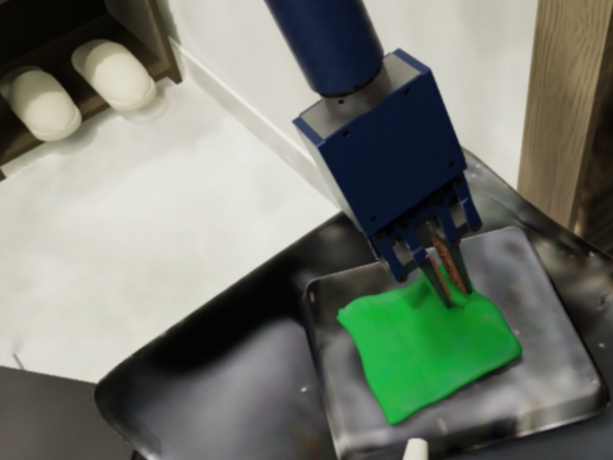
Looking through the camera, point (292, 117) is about 4.4 feet away.
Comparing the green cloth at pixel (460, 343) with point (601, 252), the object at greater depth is point (601, 252).
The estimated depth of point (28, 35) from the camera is 5.7 feet.
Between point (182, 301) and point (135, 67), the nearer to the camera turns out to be point (182, 301).
